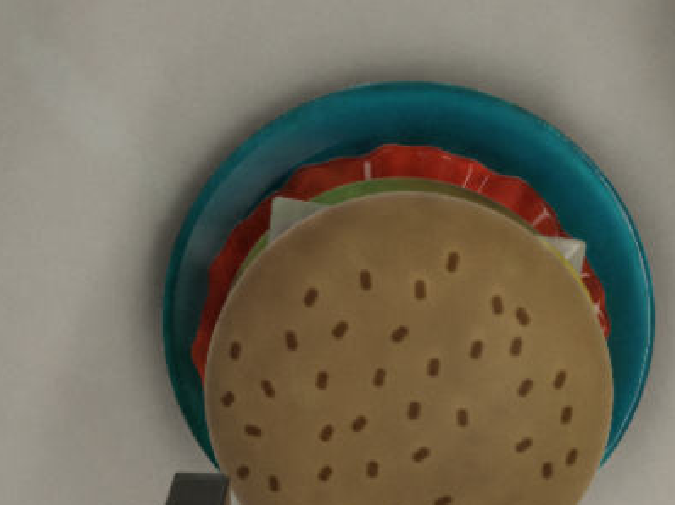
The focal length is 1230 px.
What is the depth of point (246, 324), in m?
0.196
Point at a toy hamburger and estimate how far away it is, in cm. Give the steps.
Position in the image: (428, 305)
Edges: (205, 412), (610, 324)
Span in pixels = sqrt((610 - 205)^2 + (412 - 324)^2) = 414 px
Actual span: about 6.7 cm
Distance from the camera = focal length * actual span / span in pixels = 1230 * 6.7 / 414 = 19.9 cm
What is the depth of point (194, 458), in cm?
26.6
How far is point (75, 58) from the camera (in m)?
0.252
